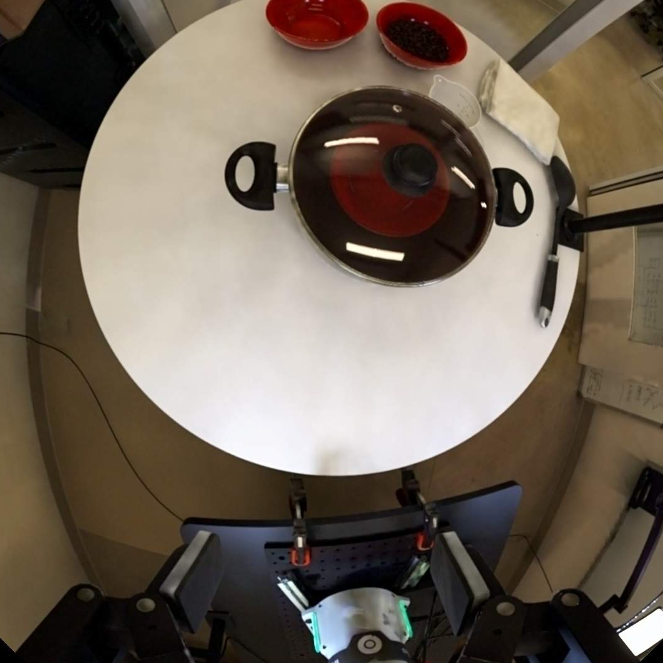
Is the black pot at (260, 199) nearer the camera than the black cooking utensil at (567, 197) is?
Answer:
Yes.
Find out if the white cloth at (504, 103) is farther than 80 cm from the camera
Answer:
No.
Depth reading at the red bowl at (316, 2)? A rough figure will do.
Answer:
34 cm.
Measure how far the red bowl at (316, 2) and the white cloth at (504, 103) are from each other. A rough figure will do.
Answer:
38 cm.
